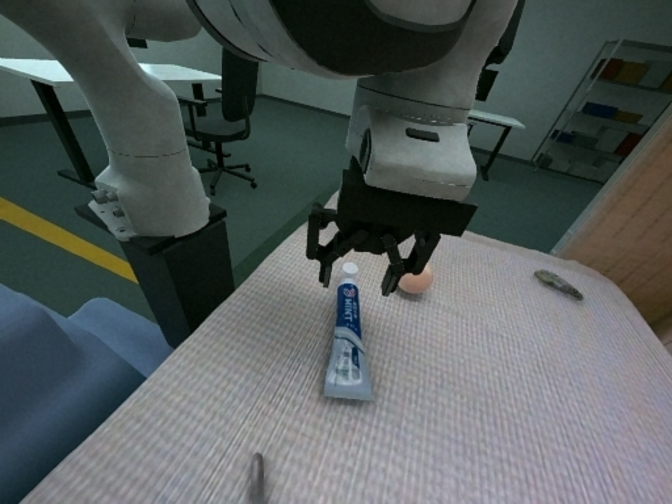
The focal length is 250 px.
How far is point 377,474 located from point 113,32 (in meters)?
0.56

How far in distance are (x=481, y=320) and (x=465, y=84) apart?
0.38 meters

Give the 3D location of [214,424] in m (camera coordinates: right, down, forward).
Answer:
(-0.125, 0.177, 0.258)

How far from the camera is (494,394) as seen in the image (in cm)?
32.8

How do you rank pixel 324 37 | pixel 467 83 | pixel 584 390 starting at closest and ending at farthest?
1. pixel 324 37
2. pixel 467 83
3. pixel 584 390

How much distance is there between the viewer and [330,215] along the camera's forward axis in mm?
255

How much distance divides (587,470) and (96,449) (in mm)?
503

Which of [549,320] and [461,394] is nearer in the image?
[461,394]

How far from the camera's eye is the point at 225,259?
58.7 centimetres

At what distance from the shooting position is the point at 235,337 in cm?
33.4

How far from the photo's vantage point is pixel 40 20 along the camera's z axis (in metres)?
0.25

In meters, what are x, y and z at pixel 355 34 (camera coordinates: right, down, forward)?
(0.008, -0.086, 0.099)

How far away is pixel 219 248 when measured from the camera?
55.8 cm

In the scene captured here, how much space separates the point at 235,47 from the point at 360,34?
12.6 centimetres

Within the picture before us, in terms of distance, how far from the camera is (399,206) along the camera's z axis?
16.5cm

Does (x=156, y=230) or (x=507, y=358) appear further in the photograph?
(x=156, y=230)

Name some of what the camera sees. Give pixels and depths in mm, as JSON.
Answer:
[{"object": "toothpaste tube", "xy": [349, 376], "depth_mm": 297}]

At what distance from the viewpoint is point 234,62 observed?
5.421 feet
